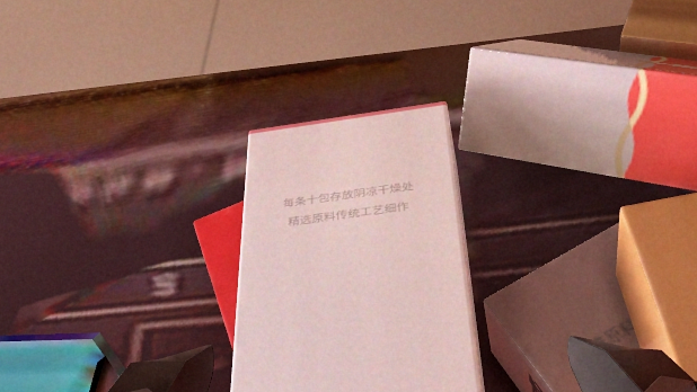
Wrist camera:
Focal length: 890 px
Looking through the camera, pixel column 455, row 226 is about 34.8 cm away.
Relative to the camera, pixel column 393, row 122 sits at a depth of 38.8 cm.
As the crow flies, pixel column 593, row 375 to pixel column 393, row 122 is 20.3 cm.
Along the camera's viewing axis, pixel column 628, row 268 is 34.1 cm out.
